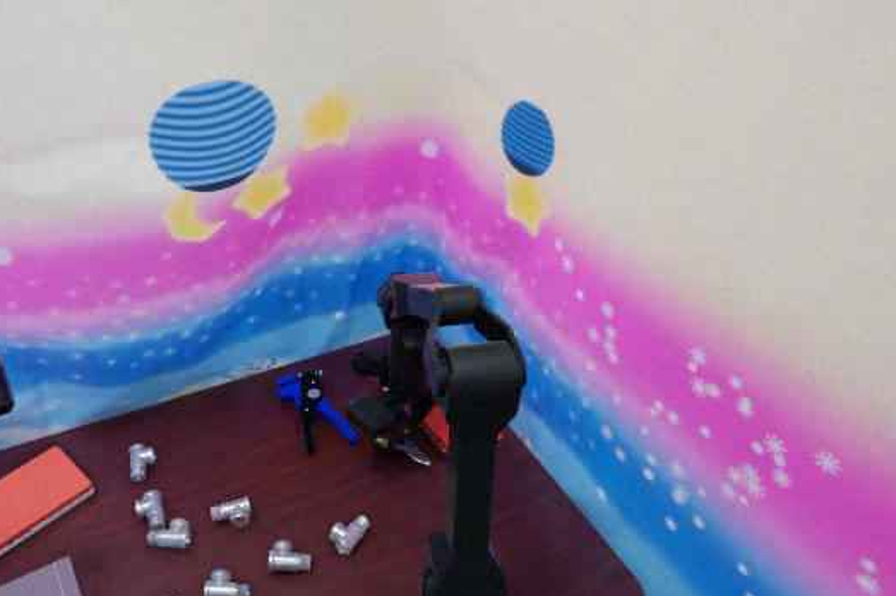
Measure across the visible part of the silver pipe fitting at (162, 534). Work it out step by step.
True size ≈ 5.8 cm
Opposite edges: (147, 534), (190, 534)
Size in pixels = 190 − 147 = 43 px
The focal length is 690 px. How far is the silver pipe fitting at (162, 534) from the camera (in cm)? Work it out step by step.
Depth = focal length × true size / size in pixels = 690 × 5.8 / 43 = 93.1 cm
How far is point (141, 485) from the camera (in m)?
0.99
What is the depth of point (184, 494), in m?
0.98
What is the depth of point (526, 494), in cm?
98.4
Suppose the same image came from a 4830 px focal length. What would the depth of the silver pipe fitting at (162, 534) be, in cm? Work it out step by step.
Depth = focal length × true size / size in pixels = 4830 × 5.8 / 43 = 651.5 cm
